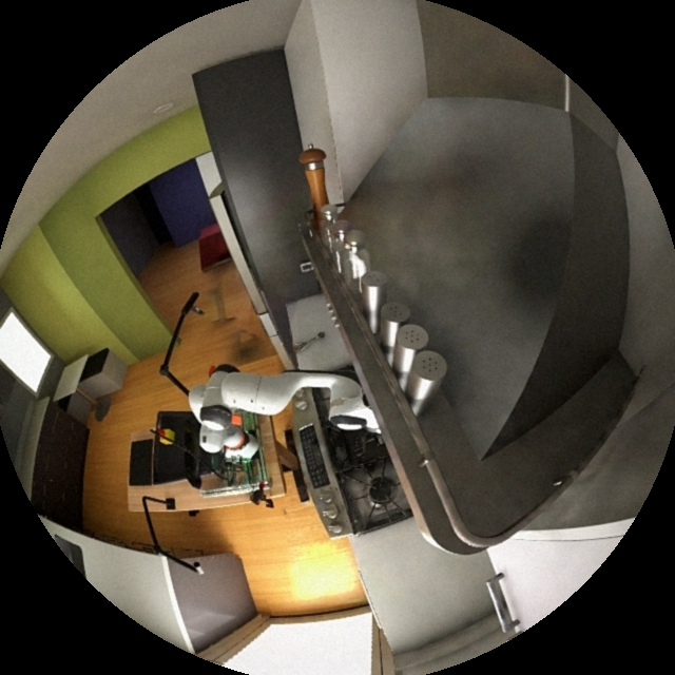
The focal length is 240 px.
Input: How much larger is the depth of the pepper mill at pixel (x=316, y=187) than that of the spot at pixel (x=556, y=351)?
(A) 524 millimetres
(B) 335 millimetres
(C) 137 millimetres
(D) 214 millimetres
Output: B
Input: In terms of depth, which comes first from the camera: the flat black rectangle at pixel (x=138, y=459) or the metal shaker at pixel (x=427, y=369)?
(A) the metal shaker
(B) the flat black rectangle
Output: A
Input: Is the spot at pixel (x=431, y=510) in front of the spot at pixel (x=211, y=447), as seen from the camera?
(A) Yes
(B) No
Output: A
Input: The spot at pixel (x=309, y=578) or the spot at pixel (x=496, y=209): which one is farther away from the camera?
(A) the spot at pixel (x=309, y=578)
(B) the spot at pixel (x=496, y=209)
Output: A
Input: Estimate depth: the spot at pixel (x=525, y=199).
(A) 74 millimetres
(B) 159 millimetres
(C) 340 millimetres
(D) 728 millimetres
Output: B
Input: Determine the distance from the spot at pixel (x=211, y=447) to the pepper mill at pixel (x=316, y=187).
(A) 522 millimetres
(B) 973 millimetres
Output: B
